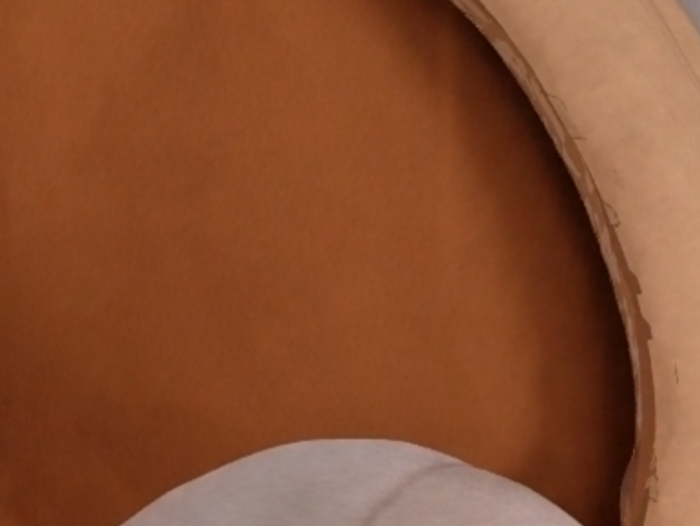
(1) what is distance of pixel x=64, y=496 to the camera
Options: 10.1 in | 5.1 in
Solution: 10.1 in
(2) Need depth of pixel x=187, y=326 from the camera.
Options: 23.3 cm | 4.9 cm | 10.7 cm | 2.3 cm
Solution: 23.3 cm
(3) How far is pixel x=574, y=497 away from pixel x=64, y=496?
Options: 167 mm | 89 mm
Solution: 89 mm
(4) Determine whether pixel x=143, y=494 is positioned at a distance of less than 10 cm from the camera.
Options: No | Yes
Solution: No
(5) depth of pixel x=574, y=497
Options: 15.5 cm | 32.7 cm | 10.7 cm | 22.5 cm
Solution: 22.5 cm
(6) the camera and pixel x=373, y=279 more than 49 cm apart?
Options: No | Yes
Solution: No
